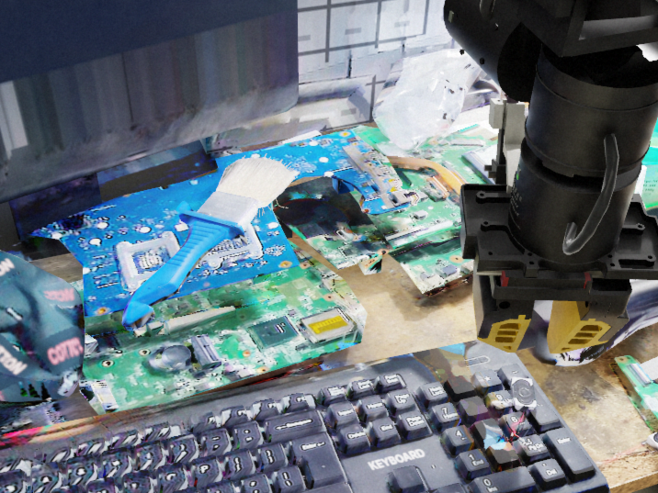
[request] In three-dimensional space, how far apart are the blue handled paint brush @ x=248, y=185 and the spot at pixel x=376, y=173 (mm)?
[reply] Roughly 107 mm.
[request] Okay, how far behind the spot at pixel x=575, y=32 does the plastic bag @ x=430, y=97 sit (mm)?
[reply] by 457 mm
[request] Please report the distance between the lens and the blue handled paint brush @ x=248, y=185. Measure in mm.
[reply] It's 670 mm away.
